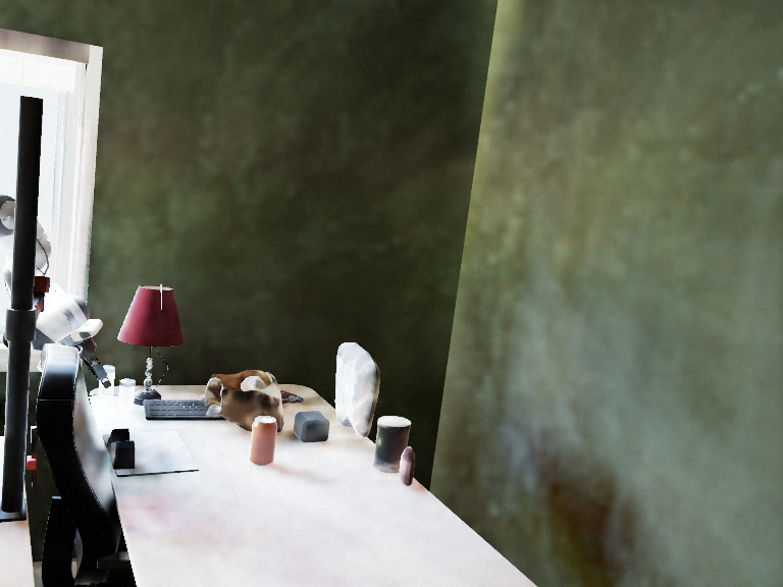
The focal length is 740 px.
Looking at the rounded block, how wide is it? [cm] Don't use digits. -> Eleven centimetres
